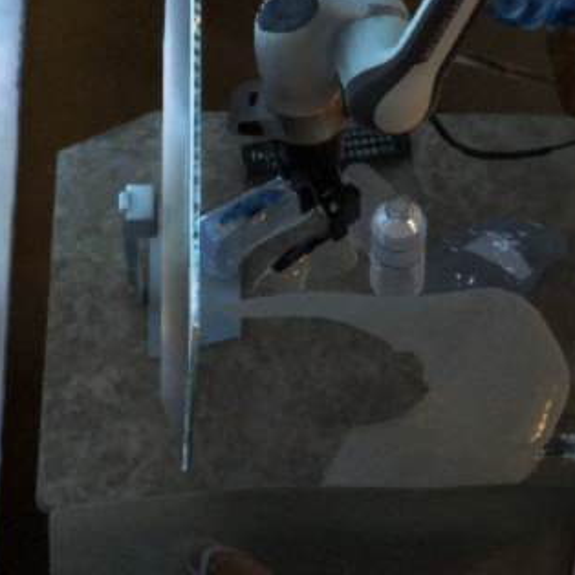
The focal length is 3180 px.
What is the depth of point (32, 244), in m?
4.492
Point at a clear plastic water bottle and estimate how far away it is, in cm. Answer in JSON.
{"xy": [398, 277], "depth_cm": 373.3}
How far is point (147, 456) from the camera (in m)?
3.713
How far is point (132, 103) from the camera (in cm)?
460.2
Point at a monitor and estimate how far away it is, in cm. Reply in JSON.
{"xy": [195, 293], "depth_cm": 330.4}
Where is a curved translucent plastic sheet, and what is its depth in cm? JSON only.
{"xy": [497, 343], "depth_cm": 367.9}
